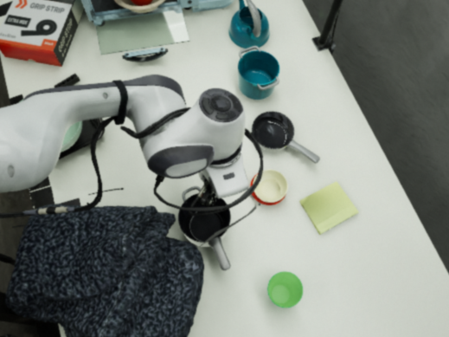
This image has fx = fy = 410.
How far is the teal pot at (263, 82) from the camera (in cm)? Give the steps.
Actual size ≈ 14.0 cm
Opposite edges: (258, 46), (258, 99)
Size in pixels = 99 - 46 = 53 px
Depth = focal length · actual size / size in pixels = 410 · 14.0 / 53 = 108.3 cm
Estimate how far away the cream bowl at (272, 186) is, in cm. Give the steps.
Actual size ≈ 8.2 cm
Opposite edges: (265, 201), (279, 172)
Size in pixels = √((279 - 265)² + (201 - 172)²) = 32 px
Depth = focal length · actual size / size in pixels = 410 · 8.2 / 32 = 105.1 cm
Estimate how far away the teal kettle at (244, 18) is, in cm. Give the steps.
Actual size ≈ 10.9 cm
Opposite edges: (232, 15), (268, 26)
Size in pixels = √((268 - 232)² + (26 - 15)²) = 38 px
Depth = focal length · actual size / size in pixels = 410 · 10.9 / 38 = 117.6 cm
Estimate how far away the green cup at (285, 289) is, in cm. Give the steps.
Actual size ≈ 8.3 cm
Opposite edges: (285, 271), (285, 307)
Size in pixels = 307 - 271 = 36 px
Depth = focal length · actual size / size in pixels = 410 · 8.3 / 36 = 94.5 cm
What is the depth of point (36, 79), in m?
1.13
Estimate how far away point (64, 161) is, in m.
1.05
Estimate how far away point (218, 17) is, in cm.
125.6
